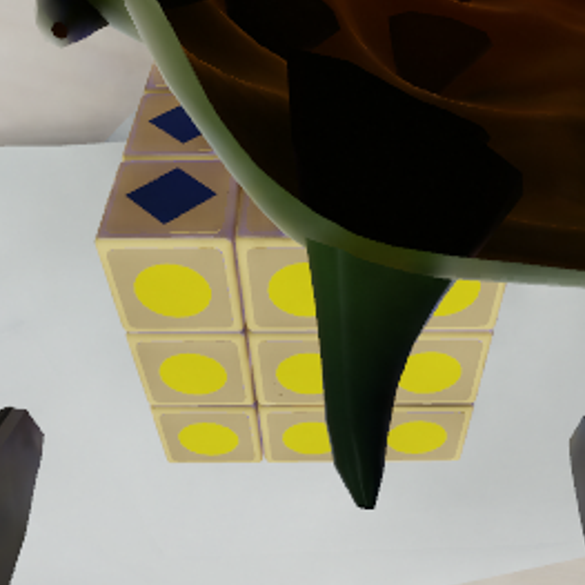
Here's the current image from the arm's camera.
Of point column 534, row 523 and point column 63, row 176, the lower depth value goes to point column 63, row 176.
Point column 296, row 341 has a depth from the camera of 0.11 m.
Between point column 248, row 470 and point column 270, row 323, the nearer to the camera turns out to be point column 270, row 323.
